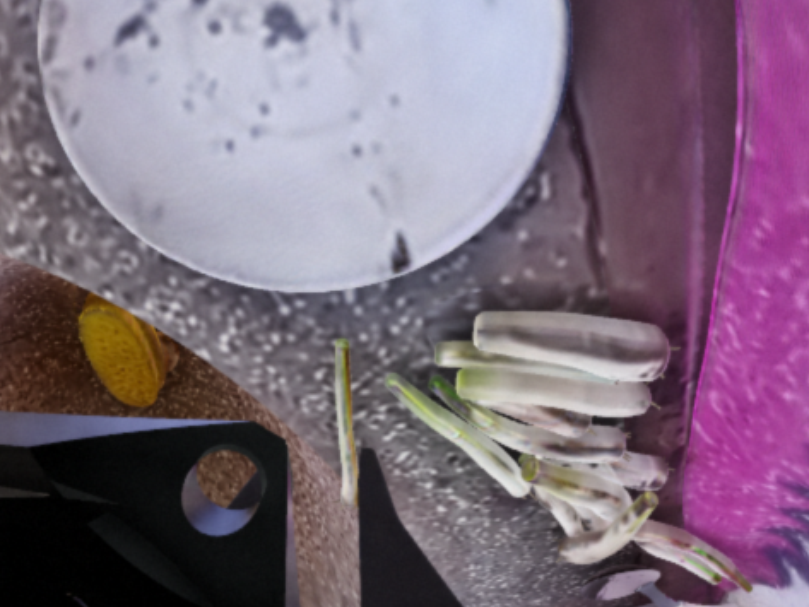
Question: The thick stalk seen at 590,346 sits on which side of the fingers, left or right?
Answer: Right.

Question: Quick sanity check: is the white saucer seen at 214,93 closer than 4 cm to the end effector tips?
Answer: Nope.

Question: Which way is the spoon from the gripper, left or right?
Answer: Right.

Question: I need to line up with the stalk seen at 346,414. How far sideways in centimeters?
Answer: Right by 0.3 cm.

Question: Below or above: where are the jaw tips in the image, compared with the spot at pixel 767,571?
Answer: Above.

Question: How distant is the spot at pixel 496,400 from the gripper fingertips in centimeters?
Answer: About 5.3 cm.

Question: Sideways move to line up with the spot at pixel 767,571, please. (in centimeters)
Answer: Right by 20.5 cm.

